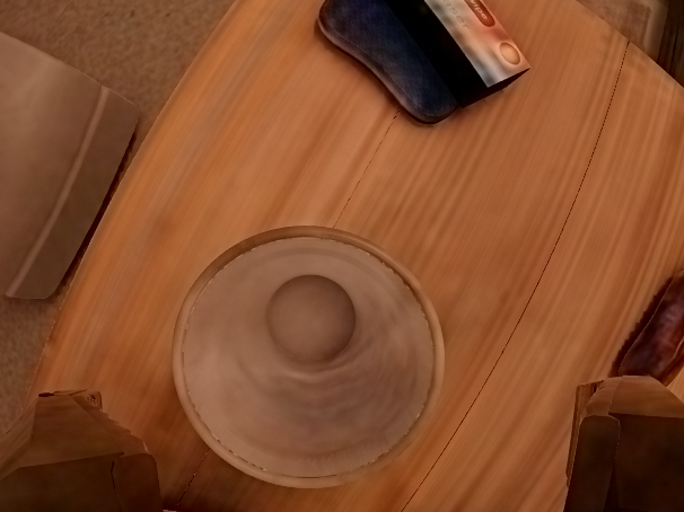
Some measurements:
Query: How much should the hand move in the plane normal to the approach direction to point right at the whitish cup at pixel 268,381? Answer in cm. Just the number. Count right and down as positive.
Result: [-3.5, 1.4]
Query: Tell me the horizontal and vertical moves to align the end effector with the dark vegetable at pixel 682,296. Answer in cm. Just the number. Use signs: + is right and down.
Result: [27.2, -2.2]
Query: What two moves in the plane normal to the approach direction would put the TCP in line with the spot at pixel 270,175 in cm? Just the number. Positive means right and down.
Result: [-4.0, -11.0]
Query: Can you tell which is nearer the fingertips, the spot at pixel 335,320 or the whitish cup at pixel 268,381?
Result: whitish cup
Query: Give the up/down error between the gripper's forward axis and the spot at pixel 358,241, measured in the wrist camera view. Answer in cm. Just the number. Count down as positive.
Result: -5.9
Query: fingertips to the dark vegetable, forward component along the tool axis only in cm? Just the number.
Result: 13.5
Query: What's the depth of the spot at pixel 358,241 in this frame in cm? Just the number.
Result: 16.5
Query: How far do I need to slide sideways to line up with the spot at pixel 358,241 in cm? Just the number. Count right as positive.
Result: 0.8
